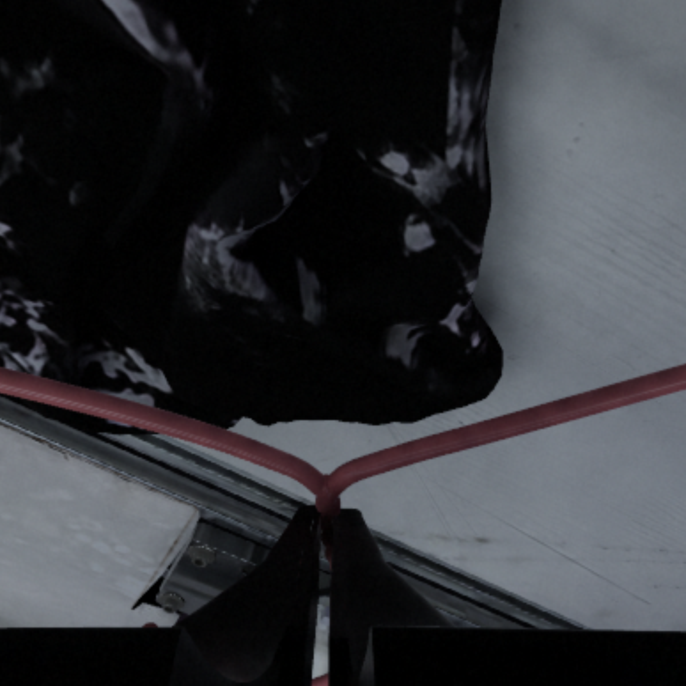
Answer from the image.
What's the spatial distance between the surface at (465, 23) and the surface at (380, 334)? Roughly 11.6 centimetres
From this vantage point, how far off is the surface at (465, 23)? Roughly 21.4 centimetres
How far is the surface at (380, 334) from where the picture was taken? Roughly 28.4 centimetres
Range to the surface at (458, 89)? Roughly 22.6 centimetres
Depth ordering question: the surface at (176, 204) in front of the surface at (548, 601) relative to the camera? Yes
